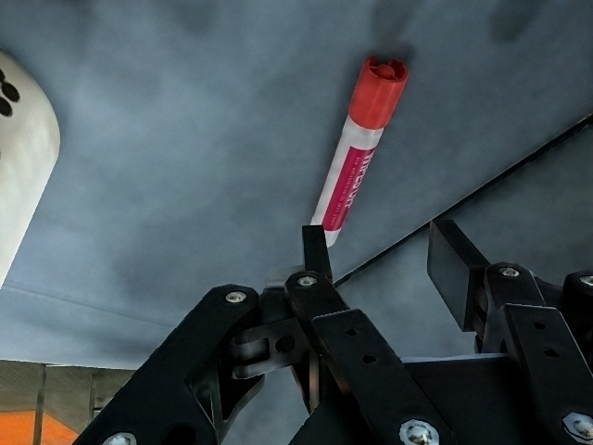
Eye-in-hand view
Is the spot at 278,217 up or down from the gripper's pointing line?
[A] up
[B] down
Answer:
B
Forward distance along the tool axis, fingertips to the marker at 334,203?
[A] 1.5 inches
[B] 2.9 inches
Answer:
B
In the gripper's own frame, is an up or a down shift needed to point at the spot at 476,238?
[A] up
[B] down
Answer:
B
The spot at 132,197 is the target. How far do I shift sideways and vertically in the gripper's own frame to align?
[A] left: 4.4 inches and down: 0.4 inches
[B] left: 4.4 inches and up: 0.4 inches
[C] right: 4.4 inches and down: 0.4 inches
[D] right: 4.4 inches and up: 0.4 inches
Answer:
A
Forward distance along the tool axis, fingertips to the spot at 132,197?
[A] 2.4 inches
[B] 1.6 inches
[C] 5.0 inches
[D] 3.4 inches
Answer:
D
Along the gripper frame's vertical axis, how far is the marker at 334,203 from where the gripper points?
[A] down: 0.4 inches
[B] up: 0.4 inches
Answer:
A
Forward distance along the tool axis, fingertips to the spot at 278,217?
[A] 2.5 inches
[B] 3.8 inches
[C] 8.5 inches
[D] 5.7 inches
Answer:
B
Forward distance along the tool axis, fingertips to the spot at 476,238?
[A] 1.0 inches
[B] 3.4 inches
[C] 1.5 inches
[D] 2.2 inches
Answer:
B
